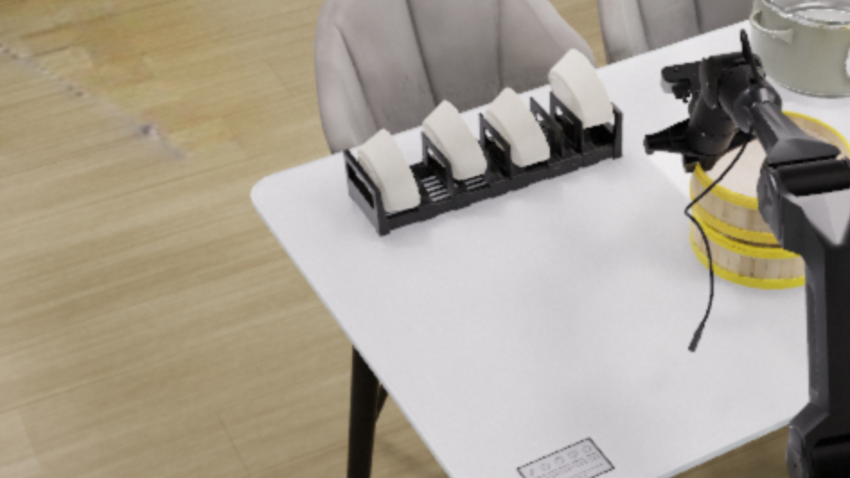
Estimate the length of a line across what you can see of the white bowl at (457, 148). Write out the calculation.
Physical span ≈ 10.6 cm
Opposite edges: (433, 111), (477, 175)
Span in the image = sqrt((477 - 433)^2 + (175 - 111)^2) = 78 px
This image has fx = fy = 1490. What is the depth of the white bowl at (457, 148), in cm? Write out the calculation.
Distance = focal length * physical span / span in the image = 1490 * 10.6 / 78 = 202.5 cm
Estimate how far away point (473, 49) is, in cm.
236.7
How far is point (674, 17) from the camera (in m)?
2.568
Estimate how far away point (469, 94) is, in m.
2.391
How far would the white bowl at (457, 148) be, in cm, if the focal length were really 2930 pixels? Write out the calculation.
Distance = focal length * physical span / span in the image = 2930 * 10.6 / 78 = 398.2 cm
